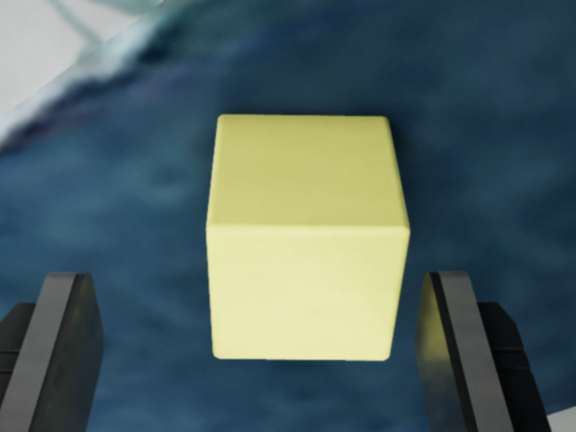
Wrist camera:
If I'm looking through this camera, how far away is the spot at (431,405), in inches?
The spot at (431,405) sits about 5 in away.
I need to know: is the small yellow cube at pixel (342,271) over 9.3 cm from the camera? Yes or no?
Yes.
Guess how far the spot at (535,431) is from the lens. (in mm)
The depth is 114 mm.
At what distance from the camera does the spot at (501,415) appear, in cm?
Roughly 11 cm.
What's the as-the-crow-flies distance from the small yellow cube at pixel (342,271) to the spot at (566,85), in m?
Around 0.06 m, point to point.
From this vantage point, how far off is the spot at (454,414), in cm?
I'd estimate 12 cm.
